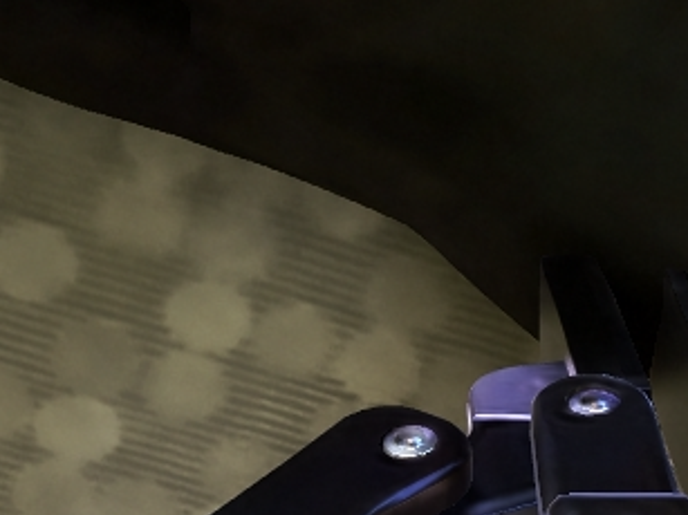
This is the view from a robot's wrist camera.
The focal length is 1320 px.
Point (628,348) and point (512,220): which is further from the camera?
Answer:
point (512,220)
In this picture, how far from the camera is point (196,99) (centimetres)? A rough figure will do. Leave out the unit.
Answer:
17
What is the depth value of point (290,399) (centimetres)? A rough figure will do. Leave out the unit.
Answer:
23
Tell me the distance from the viewpoint to point (220,245). Use centimetres. A rough figure will do. Leave out the unit.
Answer:
22
In the actual world, point (59,146) is how far from point (290,399) (centimetres)? A rough figure will do. Leave out the unit.
Answer:
6
How far from the camera would you say point (254,334) is (centimetres)? A rough figure will do. Leave out the unit.
Answer:
22
Point (59,146) is how far from the camera (centimetres)? A rough figure will do. Leave out the unit.
Answer:
21
